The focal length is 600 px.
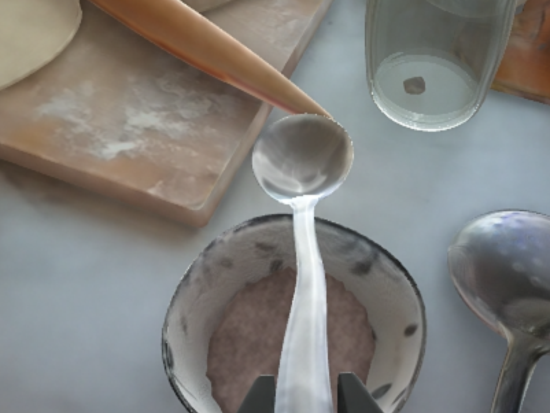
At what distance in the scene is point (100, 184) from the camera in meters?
0.36

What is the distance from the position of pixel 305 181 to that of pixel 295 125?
0.03m

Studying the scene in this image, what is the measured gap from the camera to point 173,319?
27.1cm

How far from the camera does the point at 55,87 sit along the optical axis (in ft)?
1.28

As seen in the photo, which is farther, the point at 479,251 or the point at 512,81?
the point at 512,81

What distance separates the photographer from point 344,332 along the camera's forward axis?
298 mm

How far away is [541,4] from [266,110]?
0.754ft

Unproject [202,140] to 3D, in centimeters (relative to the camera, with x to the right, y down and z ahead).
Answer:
(-4.3, -3.9, 36.3)

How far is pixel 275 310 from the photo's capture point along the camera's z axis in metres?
0.30

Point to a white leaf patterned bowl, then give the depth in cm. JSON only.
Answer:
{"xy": [257, 239], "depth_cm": 30.1}

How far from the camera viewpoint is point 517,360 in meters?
0.28

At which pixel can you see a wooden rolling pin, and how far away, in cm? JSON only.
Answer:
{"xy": [222, 59], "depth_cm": 36.3}

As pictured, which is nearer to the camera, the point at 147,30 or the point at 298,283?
the point at 298,283

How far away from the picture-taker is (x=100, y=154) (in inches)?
14.19

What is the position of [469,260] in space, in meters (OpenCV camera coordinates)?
(0.102, 0.028, 0.309)

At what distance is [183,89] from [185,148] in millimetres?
48

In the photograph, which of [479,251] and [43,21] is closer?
[479,251]

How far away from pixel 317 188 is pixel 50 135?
21.3 cm

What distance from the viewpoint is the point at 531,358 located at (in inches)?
10.81
